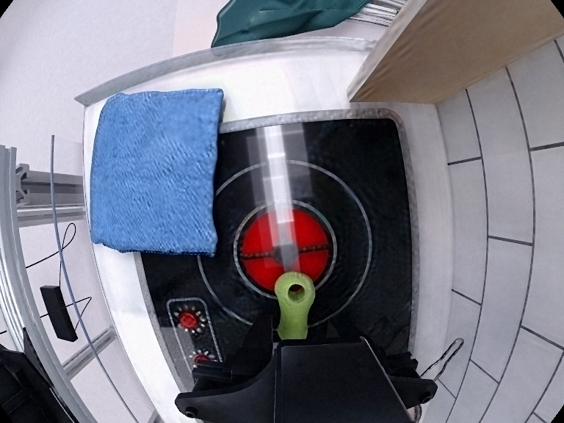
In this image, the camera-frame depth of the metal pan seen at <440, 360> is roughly eleven centimetres.
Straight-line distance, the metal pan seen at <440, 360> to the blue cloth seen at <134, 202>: twenty-three centimetres.
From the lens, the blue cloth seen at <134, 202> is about thirteen centimetres away.
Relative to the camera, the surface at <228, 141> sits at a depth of thirteen centimetres.
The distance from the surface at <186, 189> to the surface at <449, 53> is fifteen centimetres.
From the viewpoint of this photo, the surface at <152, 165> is twelve centimetres away.
